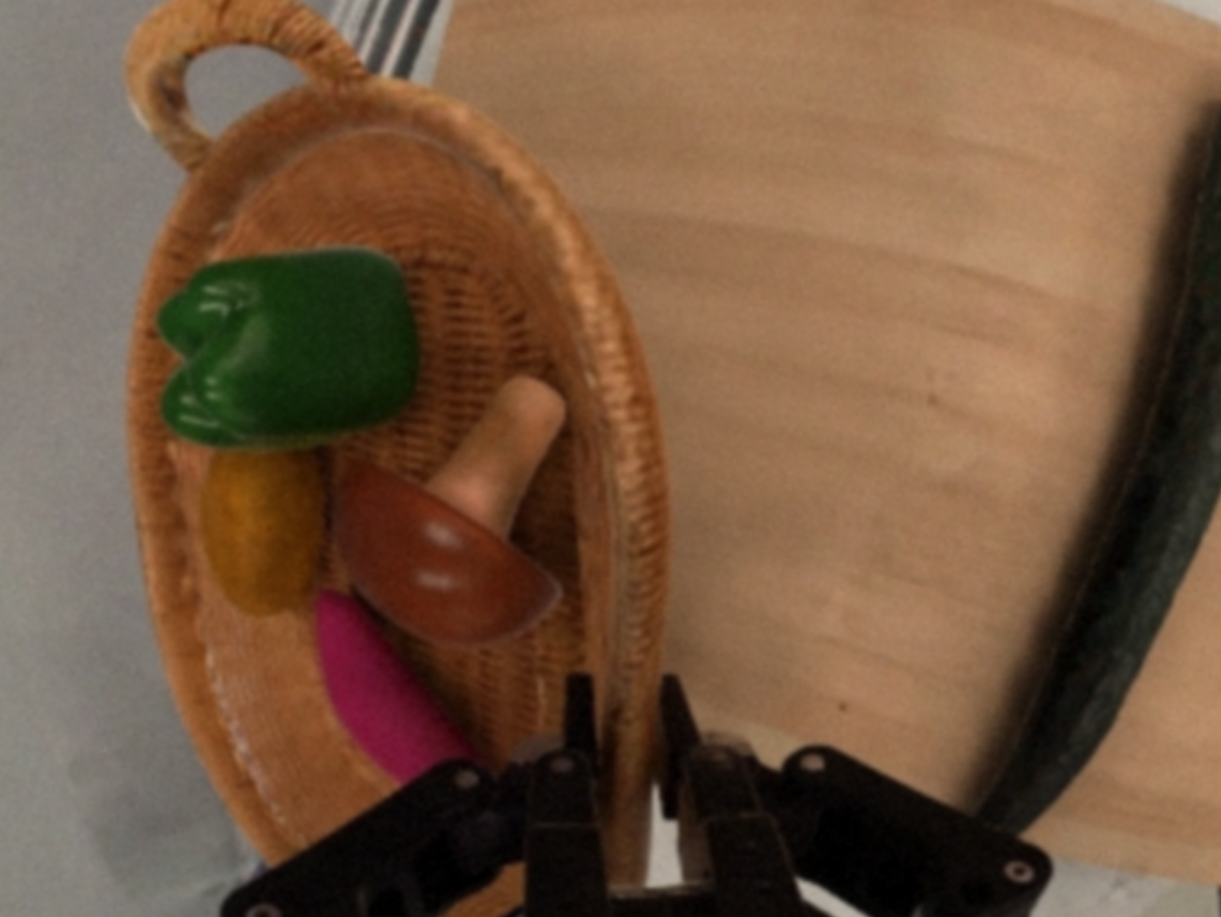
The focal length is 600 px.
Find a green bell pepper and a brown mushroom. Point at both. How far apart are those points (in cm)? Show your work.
Green bell pepper: at (272, 369), depth ≈ 15.0 cm
Brown mushroom: at (460, 576), depth ≈ 14.0 cm
Gap in the image plane ≈ 7.8 cm
Depth gap = 15.0 − 14.0 = 1.0 cm
Distance = √(gap in the image plane² + depth gap²) = √(7.8² + 1.0²) = 7.9 cm
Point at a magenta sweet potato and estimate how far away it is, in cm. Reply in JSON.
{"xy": [366, 676], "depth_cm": 21.0}
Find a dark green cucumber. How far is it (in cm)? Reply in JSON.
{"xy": [1128, 602], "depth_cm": 12.6}
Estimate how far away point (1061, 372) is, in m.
0.157
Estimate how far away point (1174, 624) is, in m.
0.137
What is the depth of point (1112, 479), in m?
0.150
